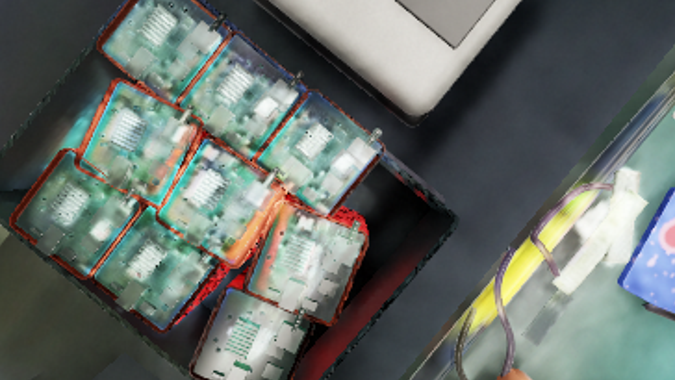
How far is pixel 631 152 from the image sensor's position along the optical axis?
0.18 meters

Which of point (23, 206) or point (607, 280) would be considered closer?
point (607, 280)

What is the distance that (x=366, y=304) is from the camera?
0.58 meters

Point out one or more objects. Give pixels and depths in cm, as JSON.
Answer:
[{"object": "circuit board", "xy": [156, 134], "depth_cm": 50.8}]

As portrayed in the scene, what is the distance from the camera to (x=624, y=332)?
189mm

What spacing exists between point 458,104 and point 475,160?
5.44 inches

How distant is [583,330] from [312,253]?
34.6 cm

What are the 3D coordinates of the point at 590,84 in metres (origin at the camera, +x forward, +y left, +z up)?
(0.883, -0.605, 0.253)

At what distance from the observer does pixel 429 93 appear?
71.8 centimetres

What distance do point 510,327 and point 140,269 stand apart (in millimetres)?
473

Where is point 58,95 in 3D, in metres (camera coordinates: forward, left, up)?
(0.526, 0.361, 0.125)

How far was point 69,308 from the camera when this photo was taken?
98.9 centimetres

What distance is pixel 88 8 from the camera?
0.93 meters

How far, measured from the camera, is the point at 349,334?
0.55 metres

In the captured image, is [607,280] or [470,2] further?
[470,2]

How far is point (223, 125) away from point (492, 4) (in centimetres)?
53.9

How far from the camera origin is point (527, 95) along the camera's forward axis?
2.929 feet
